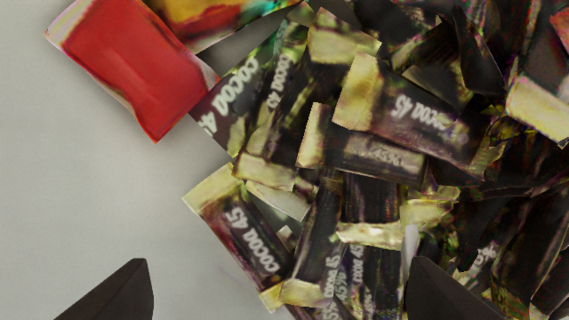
i need the depth for point (415, 308)
A) 105 mm
B) 176 mm
A) 105 mm

Estimate how far the small red packet at pixel (122, 69) lies from point (332, 217) in the physical scene.
A) 222 mm
B) 23 mm
C) 104 mm
D) 49 mm
C) 104 mm

The small red packet at pixel (122, 69) is how far from the camera?
A) 189 mm
B) 126 mm
A) 189 mm

How far does the camera sit from point (187, 133)?
A) 62 mm
B) 381 mm
C) 208 mm
D) 113 mm
C) 208 mm

depth of point (562, 259)
A) 116 mm
B) 200 mm
B) 200 mm

How far apart, point to point, are point (179, 193) and point (562, 259)?
A) 243 mm
B) 161 mm
B) 161 mm

Which of point (383, 0) and point (332, 217) is at the front, depth-wise?
A) point (383, 0)
B) point (332, 217)
A) point (383, 0)

